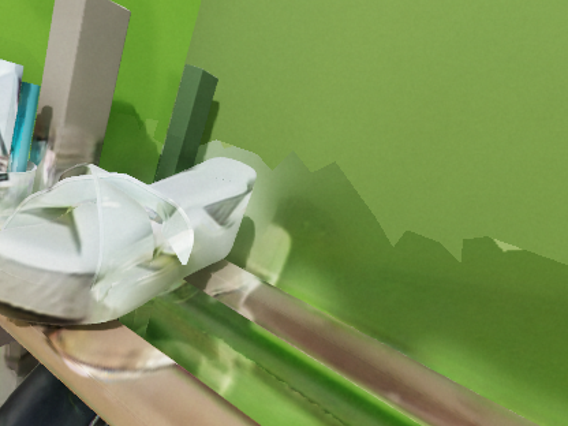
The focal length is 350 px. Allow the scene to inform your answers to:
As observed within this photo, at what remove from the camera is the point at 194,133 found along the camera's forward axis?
0.410 meters

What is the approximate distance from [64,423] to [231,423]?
0.718ft

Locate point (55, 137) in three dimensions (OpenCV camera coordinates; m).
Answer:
(-0.189, -0.063, 0.252)

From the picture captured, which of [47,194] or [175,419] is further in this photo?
[47,194]

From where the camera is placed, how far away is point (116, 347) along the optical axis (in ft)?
0.626

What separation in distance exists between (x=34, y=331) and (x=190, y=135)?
11.08 inches

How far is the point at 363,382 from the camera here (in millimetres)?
298

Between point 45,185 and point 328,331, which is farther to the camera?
point 328,331

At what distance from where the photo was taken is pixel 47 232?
18.8cm

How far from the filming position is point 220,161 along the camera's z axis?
335 mm

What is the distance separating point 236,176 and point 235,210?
0.032 metres

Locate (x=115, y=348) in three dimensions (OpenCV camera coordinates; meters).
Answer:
(-0.099, 0.079, 0.189)

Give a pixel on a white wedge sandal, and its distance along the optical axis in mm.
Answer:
[138,225], 207 mm

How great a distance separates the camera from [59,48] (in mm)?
240

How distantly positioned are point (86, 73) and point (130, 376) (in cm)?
22.9

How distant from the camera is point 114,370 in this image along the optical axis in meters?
0.176

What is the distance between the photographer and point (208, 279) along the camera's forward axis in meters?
0.333
